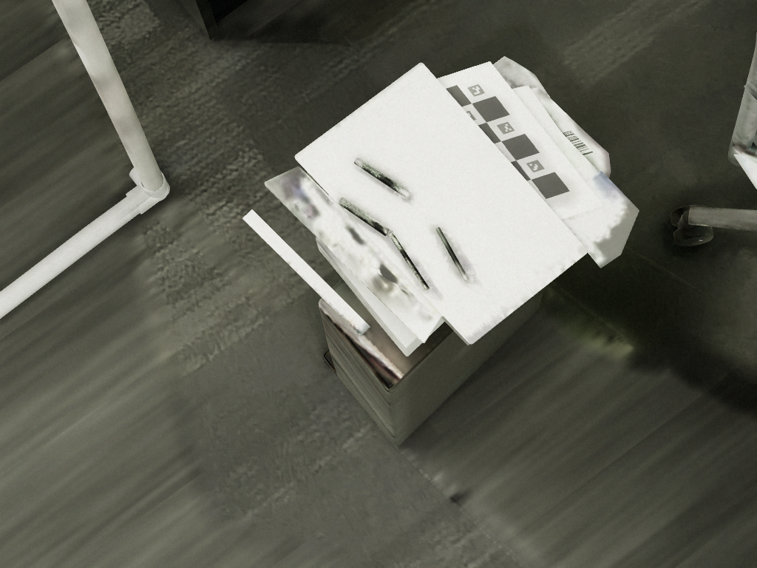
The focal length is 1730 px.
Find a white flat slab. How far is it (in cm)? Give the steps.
Pixel: (488, 174)
Opposite edges: (348, 286), (572, 119)
Size in pixels = sqrt((572 - 348)^2 + (286 - 119)^2) = 279 px
Real size ≈ 34.0 cm
Distance = focal length * real size / size in pixels = 1730 * 34.0 / 279 = 210.8 cm
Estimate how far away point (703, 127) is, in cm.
275.2
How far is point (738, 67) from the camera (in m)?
2.775
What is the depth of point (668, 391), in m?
2.651
